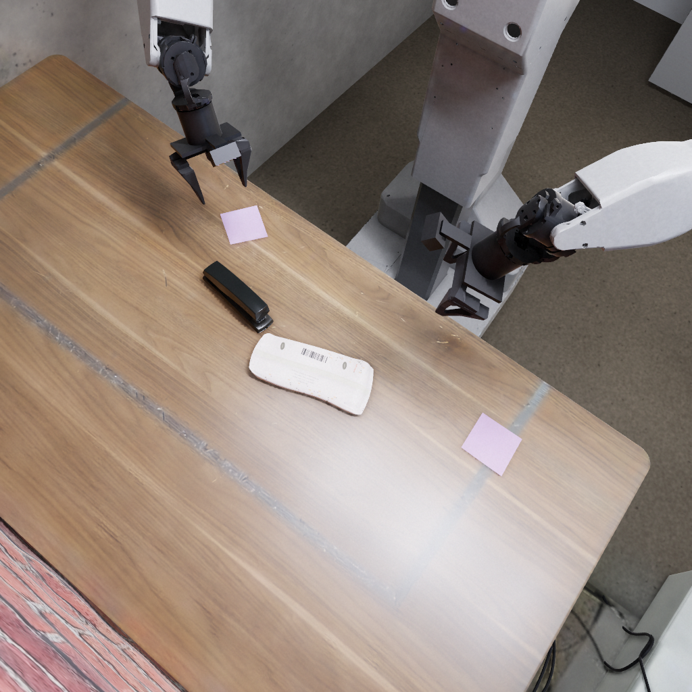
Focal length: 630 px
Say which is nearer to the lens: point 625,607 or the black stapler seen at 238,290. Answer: The black stapler seen at 238,290.
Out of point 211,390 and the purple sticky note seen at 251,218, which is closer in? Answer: Point 211,390.
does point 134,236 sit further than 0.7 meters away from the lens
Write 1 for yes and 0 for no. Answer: 1
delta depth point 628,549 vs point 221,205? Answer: 0.62 meters.
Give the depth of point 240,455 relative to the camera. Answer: 1.03 meters.
